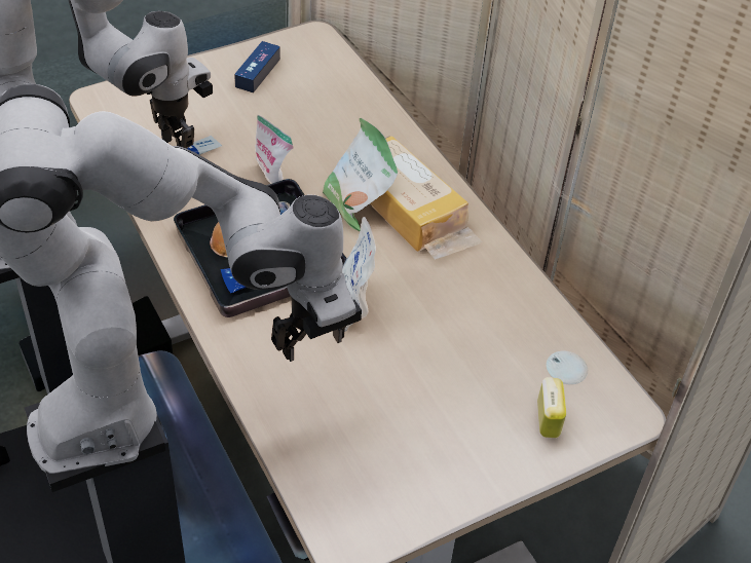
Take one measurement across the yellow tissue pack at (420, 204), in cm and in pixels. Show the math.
Physical span ≈ 14.3 cm
Edges: (397, 231), (442, 180)
Apparent span = sqrt((442 - 397)^2 + (231 - 180)^2) = 68 px
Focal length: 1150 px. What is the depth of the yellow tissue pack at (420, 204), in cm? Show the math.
Depth = focal length * physical span / apparent span = 1150 * 14.3 / 68 = 241.8 cm
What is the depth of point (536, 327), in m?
2.213
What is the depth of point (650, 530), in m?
2.362
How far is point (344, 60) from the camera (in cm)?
278.6
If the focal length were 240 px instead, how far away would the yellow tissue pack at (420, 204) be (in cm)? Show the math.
Depth = focal length * physical span / apparent span = 240 * 14.3 / 68 = 50.5 cm
